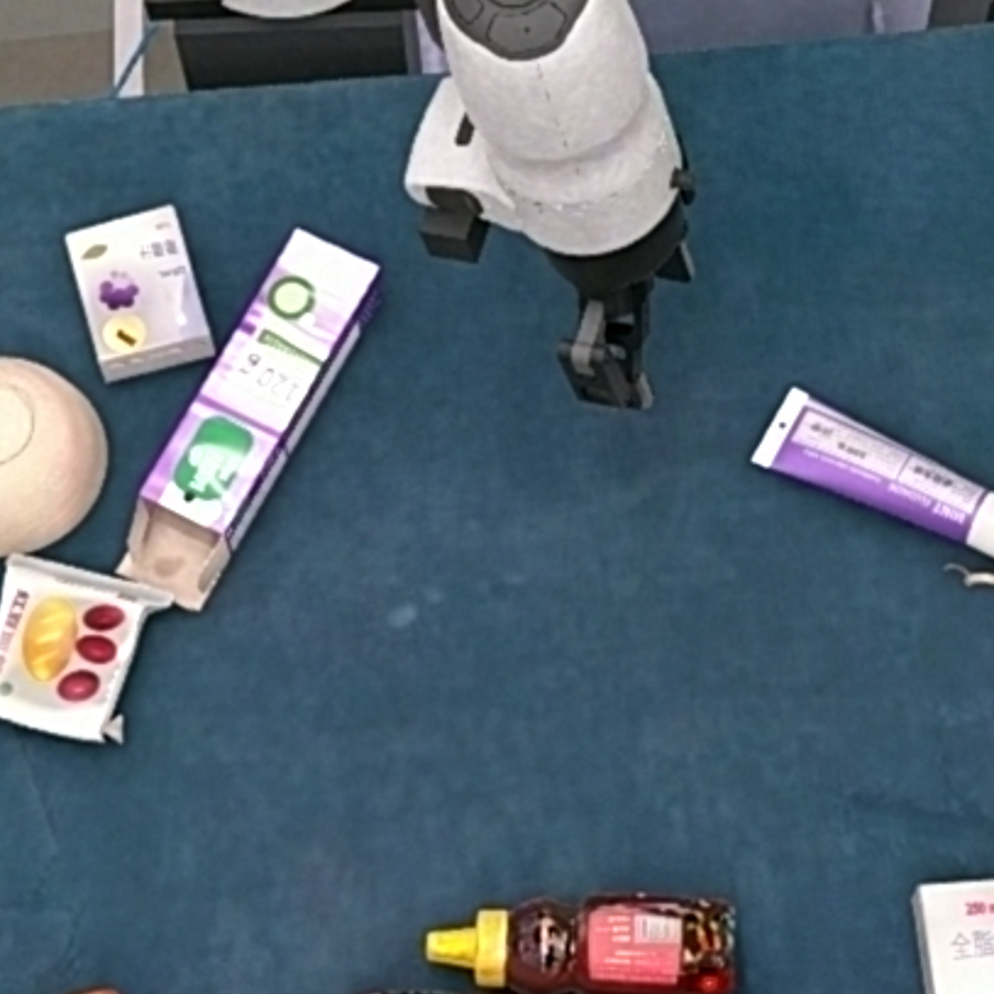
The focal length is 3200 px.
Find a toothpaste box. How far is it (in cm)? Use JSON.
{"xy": [218, 440], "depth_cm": 180.2}
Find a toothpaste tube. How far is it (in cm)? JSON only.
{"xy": [809, 433], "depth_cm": 183.1}
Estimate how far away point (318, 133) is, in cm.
192.5
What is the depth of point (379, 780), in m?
1.764
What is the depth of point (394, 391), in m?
1.857
